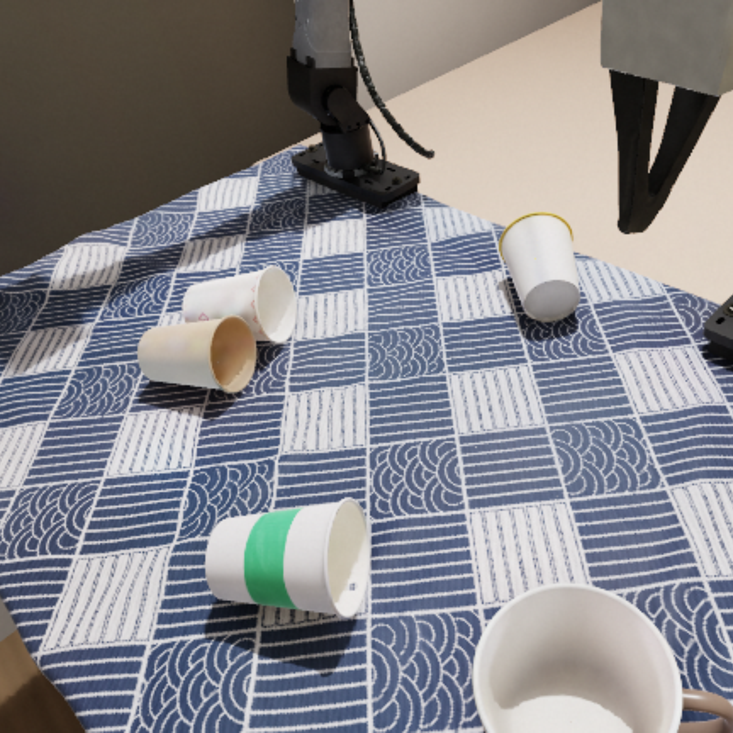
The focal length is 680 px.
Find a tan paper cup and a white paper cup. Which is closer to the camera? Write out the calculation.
Tan paper cup: pixel (224, 367), depth ≈ 66.0 cm
White paper cup: pixel (299, 574), depth ≈ 42.0 cm
Comparison: 42.0 < 66.0
Closer to the camera: white paper cup
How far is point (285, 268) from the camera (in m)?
0.787
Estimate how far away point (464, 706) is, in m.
0.407
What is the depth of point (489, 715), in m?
0.371
